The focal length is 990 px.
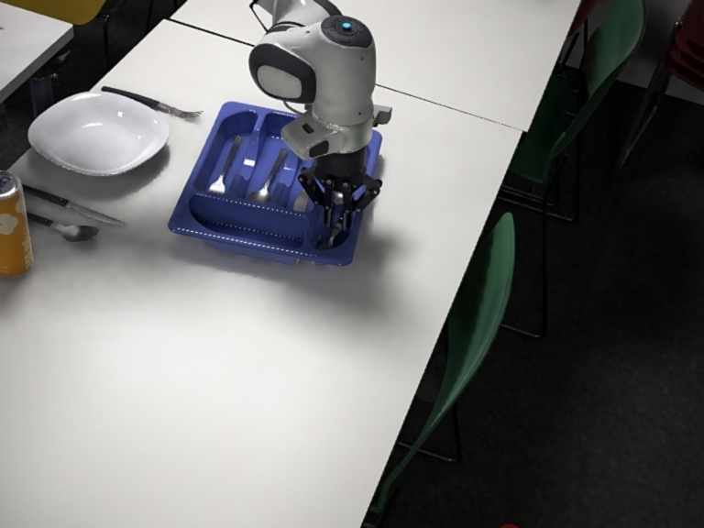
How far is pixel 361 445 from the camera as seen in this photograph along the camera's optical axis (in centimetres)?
129.8

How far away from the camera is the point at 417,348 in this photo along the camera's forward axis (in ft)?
4.692

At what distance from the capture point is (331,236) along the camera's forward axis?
1.563 m

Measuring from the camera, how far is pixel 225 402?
1.321m

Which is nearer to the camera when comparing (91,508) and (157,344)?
(91,508)

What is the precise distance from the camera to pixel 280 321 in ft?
4.710

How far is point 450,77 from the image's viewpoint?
194.6 centimetres

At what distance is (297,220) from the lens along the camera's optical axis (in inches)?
60.67

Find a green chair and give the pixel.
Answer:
[467, 343]

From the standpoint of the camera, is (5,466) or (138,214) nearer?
(5,466)

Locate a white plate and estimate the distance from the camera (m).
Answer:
(130,134), 1.688 m

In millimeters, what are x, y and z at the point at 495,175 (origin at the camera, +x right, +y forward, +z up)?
(253, 1740, 156)

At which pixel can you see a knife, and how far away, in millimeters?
(77, 207), 1546 millimeters

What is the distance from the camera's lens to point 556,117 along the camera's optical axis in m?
2.414

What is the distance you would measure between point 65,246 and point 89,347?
0.207 m

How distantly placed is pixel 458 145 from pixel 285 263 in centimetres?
45.8

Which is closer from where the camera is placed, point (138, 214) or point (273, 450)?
point (273, 450)

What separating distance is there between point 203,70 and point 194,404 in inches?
30.72

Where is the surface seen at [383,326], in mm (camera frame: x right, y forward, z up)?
(46, 1453, -92)

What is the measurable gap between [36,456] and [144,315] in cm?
26.5

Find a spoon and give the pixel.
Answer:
(262,197)
